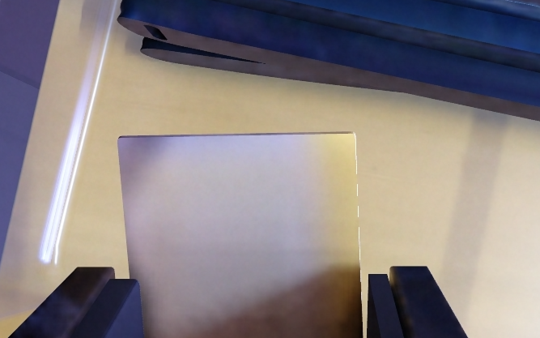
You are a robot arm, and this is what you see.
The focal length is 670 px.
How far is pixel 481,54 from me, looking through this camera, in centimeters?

21.5 cm from the camera.

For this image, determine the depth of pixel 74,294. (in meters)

Roughly 0.068 m.

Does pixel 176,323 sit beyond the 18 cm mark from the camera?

no

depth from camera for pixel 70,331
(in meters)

I'd say 0.061 m.

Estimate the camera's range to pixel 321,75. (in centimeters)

Maybe 25.3 cm.

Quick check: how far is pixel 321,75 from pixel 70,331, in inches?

7.9 in or so.

